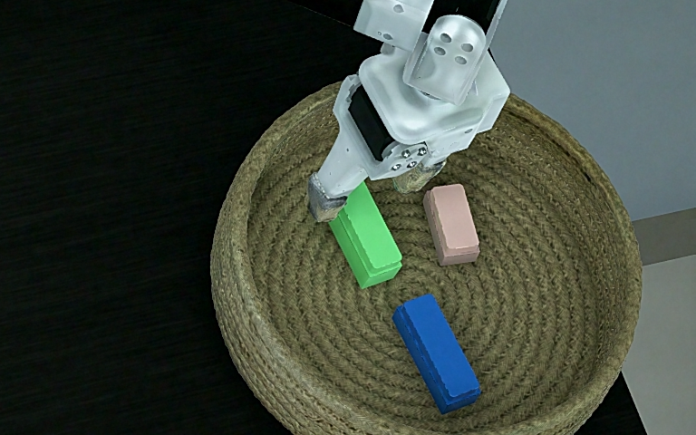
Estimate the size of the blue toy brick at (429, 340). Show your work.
Actual size ≈ 5.8 cm
Edge pixels: (409, 300), (464, 406)
Size in pixels = √((464 - 409)² + (406 - 300)²) = 119 px
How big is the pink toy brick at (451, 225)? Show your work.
Actual size ≈ 4.0 cm
Edge pixels: (440, 185), (462, 262)
Size in pixels = √((462 - 440)² + (262 - 185)²) = 80 px
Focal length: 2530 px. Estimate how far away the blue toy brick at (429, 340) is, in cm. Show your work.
Distance = focal length · actual size / size in pixels = 2530 · 5.8 / 119 = 123.3 cm
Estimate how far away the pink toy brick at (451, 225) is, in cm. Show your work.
Distance = focal length · actual size / size in pixels = 2530 · 4.0 / 80 = 126.5 cm
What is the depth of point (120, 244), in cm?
123.9
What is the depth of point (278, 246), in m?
1.253
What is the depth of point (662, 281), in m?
2.218
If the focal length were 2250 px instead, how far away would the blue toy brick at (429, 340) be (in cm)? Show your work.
Distance = focal length · actual size / size in pixels = 2250 · 5.8 / 119 = 109.7 cm
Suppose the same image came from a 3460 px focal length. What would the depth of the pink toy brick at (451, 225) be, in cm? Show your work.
Distance = focal length · actual size / size in pixels = 3460 · 4.0 / 80 = 173.0 cm
